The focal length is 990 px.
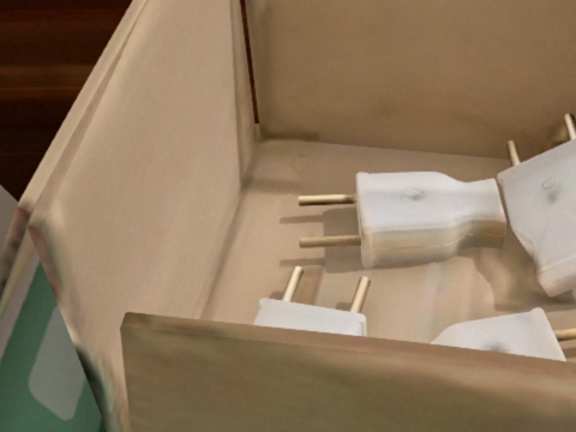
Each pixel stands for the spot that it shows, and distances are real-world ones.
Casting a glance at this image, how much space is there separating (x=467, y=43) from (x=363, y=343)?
0.573ft

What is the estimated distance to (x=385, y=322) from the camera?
0.271m

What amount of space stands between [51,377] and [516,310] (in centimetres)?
12.6

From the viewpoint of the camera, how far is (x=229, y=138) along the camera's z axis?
29.8 centimetres

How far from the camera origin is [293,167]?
0.325m

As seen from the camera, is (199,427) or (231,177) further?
(231,177)

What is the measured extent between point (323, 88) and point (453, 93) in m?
0.041

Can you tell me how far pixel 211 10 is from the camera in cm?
26.6

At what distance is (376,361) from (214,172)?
0.149 meters

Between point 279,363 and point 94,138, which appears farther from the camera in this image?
point 94,138

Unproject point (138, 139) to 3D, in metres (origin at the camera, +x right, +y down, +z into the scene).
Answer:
(-0.032, -0.016, 0.209)

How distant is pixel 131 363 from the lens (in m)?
0.154

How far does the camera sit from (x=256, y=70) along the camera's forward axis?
12.50 inches

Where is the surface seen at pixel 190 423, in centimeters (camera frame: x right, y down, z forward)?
(-1.7, 3.5, 16.9)

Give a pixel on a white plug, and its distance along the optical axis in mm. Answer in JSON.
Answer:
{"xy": [575, 186], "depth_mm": 273}

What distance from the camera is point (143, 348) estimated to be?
0.149 metres

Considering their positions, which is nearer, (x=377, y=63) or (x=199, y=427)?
(x=199, y=427)

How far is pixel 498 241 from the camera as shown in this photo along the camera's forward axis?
285 millimetres
